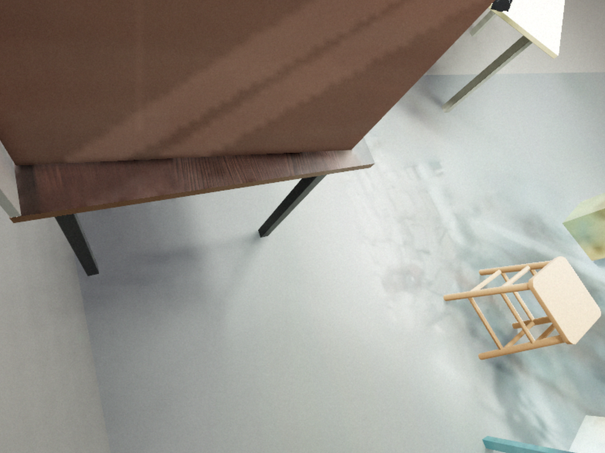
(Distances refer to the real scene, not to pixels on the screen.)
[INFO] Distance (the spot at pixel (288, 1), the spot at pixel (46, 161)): 54.5cm
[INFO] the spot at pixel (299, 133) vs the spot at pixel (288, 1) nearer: the spot at pixel (288, 1)
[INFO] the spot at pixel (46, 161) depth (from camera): 66.7cm
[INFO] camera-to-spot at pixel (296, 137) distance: 85.9cm
